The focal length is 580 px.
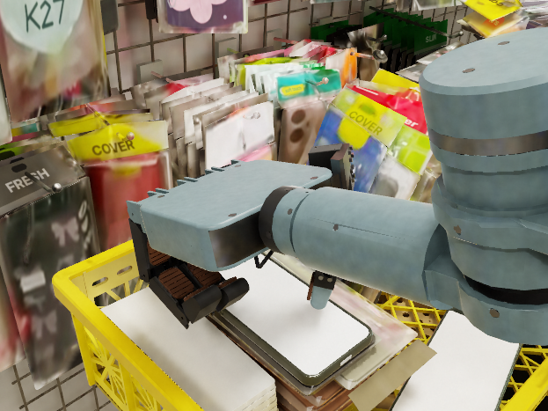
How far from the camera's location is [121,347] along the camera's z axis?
418 mm

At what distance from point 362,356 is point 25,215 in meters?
0.317

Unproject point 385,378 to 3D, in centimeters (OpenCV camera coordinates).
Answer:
(9.1, 14.1, 46.6)

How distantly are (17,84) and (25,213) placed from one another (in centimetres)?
14.2

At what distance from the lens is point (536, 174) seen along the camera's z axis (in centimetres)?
18.9

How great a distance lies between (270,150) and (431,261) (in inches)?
18.36

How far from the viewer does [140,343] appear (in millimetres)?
476

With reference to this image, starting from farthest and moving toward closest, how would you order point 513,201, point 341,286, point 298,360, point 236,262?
1. point 341,286
2. point 298,360
3. point 236,262
4. point 513,201

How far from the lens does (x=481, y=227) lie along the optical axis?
200 millimetres

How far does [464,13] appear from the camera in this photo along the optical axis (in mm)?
1337

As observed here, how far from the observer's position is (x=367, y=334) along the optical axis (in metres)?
0.463

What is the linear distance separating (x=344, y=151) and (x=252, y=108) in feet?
0.926

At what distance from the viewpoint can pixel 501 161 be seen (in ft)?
0.616

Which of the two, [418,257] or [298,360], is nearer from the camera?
[418,257]

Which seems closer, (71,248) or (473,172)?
(473,172)

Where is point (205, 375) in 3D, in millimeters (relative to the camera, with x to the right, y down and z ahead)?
(-53, 132, 450)

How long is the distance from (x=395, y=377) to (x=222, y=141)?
31.7cm

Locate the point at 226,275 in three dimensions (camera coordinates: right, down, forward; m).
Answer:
(-0.042, 0.062, 0.521)

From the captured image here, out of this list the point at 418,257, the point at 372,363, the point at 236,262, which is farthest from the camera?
the point at 372,363

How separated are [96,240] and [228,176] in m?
0.235

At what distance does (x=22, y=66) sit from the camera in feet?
1.370

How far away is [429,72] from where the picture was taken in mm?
209

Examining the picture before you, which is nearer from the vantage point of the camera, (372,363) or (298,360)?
(298,360)
